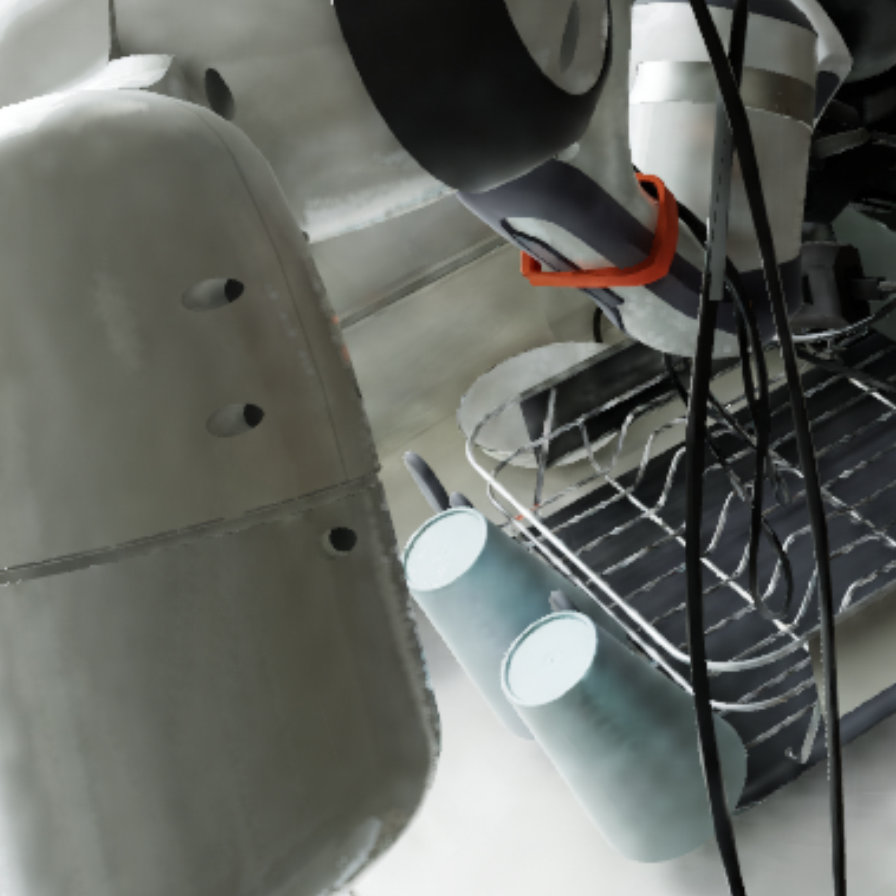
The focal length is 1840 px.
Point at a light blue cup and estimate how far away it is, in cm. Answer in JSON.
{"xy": [620, 764], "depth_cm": 90.4}
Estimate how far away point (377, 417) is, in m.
1.368
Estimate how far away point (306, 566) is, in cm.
43.2
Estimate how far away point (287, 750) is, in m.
0.426
